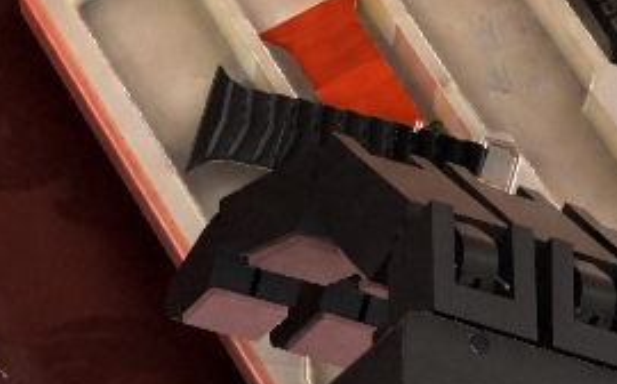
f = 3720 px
Prompt: distance from the surface at 149,104 to the surface at 380,220 in inches? Round it. Leave out the unit.
Response: 10

Prompt: Depth of the surface at 149,104 minus depth of the surface at 423,200 in inches? Round it. Leave out the unit.
Response: 10

Prompt: Depth of the surface at 444,197 from the viewer in inches? Round it. Leave out the unit.
Response: 36

Prompt: The surface at 295,161 is how far from the camera in inches? Round it. Leave out the unit.
Response: 38

Prompt: Quick one: depth of the surface at 138,53 in inches? Round it. Leave out the unit.
Response: 45

Prompt: How far into the scene is the surface at 380,220, counting from the camera in inches? Round it. Leave out the unit.
Response: 36

